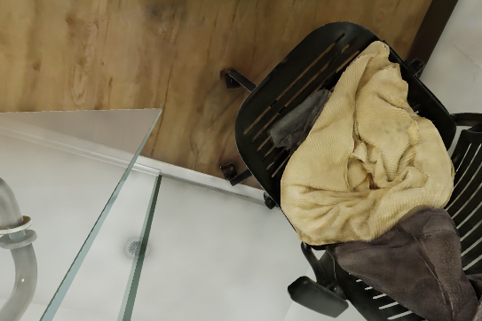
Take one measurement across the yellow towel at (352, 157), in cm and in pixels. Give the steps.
Actual size ≈ 39.9 cm
Edge pixels: (280, 199), (421, 117)
Size in the image = √((421 - 280)² + (199 - 117)²) = 163 px
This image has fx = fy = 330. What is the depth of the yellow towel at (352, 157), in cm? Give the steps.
Depth = focal length × actual size / size in the image = 330 × 39.9 / 163 = 80.8 cm
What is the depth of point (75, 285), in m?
1.400
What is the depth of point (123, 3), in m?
1.035
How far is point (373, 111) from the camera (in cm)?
75.0
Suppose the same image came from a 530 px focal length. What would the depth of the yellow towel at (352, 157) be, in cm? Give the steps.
Depth = focal length × actual size / size in the image = 530 × 39.9 / 163 = 129.7 cm
